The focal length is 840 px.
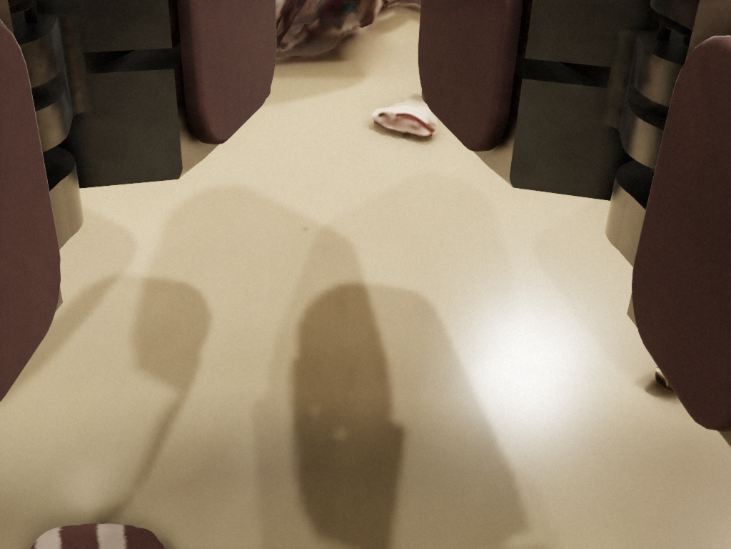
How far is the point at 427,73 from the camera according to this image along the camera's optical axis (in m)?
0.133

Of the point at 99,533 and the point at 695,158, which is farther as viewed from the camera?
the point at 99,533

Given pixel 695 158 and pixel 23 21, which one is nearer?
pixel 695 158

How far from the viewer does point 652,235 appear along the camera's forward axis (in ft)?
0.255

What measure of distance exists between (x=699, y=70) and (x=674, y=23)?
0.029 meters

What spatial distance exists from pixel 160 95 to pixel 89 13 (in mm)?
13

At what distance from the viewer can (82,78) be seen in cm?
10.3

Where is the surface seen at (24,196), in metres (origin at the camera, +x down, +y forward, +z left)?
(-0.007, 0.072, 0.029)

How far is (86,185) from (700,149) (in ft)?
0.250

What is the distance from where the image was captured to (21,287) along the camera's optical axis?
0.073 m

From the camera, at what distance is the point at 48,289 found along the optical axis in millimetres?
79

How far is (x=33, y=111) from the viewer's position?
73mm

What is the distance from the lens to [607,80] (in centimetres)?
10.5

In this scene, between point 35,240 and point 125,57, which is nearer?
point 35,240

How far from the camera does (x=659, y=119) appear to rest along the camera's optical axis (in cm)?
9.6

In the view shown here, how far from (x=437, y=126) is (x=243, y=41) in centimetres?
8.7

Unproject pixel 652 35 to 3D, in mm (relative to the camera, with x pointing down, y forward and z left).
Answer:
(-28, 99, -34)
